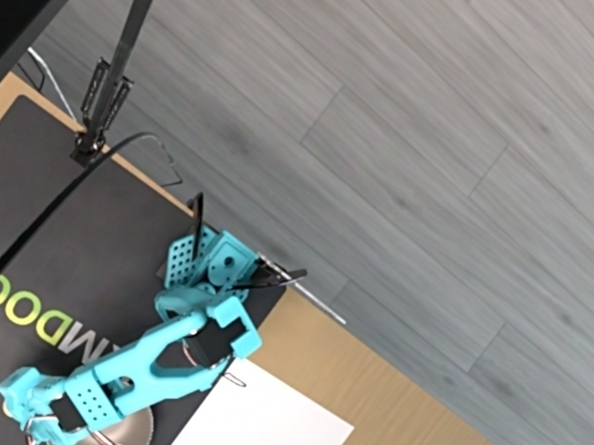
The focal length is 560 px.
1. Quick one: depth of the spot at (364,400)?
76 centimeters
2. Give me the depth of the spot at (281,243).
148 centimeters
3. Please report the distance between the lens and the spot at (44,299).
64 centimeters
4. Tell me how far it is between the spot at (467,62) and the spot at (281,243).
69 centimeters
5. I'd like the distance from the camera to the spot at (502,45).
160 centimeters
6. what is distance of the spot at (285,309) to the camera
72 centimeters
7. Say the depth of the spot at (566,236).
171 centimeters
